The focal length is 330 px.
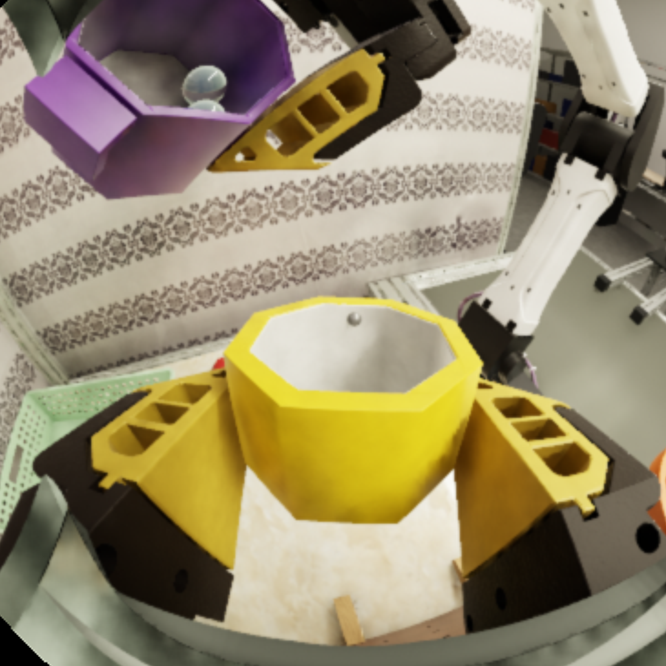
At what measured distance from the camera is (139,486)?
4.3 cm

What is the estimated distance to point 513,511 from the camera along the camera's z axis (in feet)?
0.166

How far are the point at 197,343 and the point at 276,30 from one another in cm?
63.1

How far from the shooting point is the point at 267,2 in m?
0.261

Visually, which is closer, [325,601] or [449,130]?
[325,601]

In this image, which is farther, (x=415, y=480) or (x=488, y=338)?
(x=488, y=338)

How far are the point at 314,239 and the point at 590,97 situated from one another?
46.9cm

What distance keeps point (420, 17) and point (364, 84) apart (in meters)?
0.030

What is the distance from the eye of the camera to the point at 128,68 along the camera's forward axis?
6.9 centimetres

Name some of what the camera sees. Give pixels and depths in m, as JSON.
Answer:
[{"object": "marble", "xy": [201, 79], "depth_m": 0.076}, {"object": "yellow pointed container", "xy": [380, 415], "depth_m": 0.057}]

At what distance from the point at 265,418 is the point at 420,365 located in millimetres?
56

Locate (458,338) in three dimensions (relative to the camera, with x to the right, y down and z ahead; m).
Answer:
(0.034, 0.002, 0.083)

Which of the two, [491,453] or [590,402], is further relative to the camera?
[590,402]

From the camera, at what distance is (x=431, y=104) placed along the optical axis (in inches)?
16.71

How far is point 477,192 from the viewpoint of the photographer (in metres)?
0.572

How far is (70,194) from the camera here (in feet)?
1.155

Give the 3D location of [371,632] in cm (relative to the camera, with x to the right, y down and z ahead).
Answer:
(3.1, 32.4, 24.5)

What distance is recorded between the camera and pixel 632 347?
463 mm
